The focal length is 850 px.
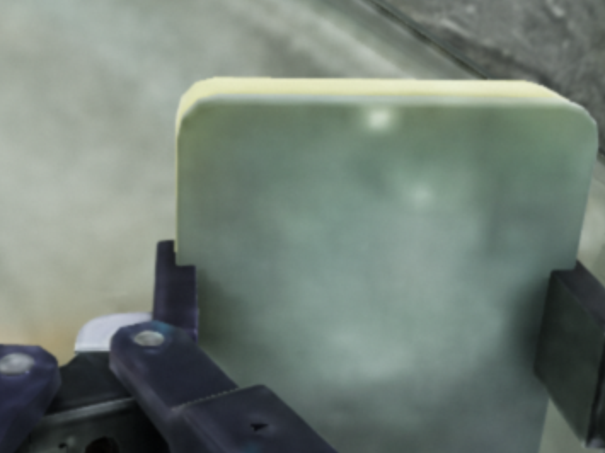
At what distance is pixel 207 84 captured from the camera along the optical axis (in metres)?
0.15

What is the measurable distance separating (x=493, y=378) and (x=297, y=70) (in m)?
0.22

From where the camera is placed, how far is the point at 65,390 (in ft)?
0.38

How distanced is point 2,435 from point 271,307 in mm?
64

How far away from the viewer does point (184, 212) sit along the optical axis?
145mm

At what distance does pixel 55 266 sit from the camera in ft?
1.26

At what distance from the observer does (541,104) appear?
0.15 m

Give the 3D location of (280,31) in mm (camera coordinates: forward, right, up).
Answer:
(357, -9, 81)

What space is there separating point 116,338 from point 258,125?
0.143 feet

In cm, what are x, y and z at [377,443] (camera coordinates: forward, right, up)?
(16.7, 1.4, -4.2)

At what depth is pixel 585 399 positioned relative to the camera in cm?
14.4

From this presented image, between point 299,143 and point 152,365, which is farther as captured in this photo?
point 299,143

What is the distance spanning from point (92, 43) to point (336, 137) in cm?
23.5

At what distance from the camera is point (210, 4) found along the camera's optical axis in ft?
1.14

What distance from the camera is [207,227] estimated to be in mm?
146

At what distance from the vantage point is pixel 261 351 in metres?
0.16

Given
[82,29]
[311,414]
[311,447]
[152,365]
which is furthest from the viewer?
[82,29]

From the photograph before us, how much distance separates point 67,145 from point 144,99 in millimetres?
40

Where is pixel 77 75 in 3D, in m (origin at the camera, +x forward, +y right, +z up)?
(0.354, -0.095, 0.064)

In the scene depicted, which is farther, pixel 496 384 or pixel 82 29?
pixel 82 29

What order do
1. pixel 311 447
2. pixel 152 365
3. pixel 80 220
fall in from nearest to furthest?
1. pixel 311 447
2. pixel 152 365
3. pixel 80 220

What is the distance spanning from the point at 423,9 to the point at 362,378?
102 millimetres

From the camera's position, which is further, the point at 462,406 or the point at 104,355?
the point at 462,406
